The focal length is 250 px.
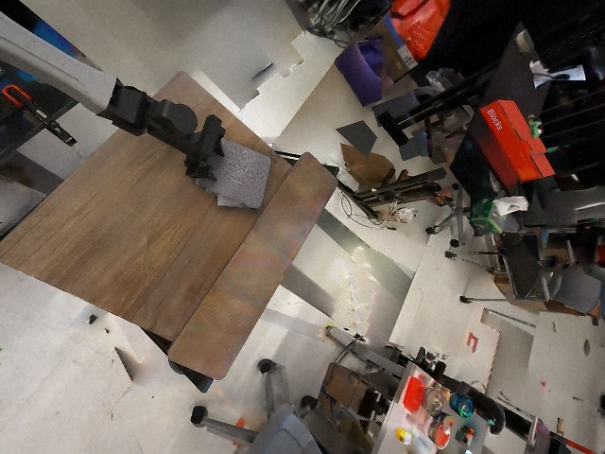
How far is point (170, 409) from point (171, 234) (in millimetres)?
1087

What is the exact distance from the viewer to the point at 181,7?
4.623ft

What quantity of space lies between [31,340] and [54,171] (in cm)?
71.0

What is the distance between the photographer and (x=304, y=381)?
62.64 inches

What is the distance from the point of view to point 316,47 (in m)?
1.82

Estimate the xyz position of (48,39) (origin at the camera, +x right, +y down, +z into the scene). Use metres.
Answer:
(-0.586, -0.433, 0.585)

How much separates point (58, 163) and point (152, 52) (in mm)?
727

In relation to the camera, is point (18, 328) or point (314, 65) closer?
point (18, 328)

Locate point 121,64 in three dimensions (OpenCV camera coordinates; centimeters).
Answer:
(-89.8, -80.5, 125.7)

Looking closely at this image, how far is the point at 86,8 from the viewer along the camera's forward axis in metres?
1.21

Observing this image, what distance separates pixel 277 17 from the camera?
169.1 cm

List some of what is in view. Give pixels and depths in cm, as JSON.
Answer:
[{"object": "gray towel", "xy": [238, 174], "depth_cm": 75.2}, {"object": "office chair", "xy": [285, 419], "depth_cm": 106.2}]

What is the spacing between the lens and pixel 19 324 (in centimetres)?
102.7

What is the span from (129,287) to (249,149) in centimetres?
48.9

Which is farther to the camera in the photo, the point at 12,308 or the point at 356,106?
the point at 356,106

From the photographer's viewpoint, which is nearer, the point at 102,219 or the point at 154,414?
the point at 102,219

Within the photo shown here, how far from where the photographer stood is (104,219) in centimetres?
61.3

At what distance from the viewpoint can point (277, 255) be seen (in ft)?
2.23
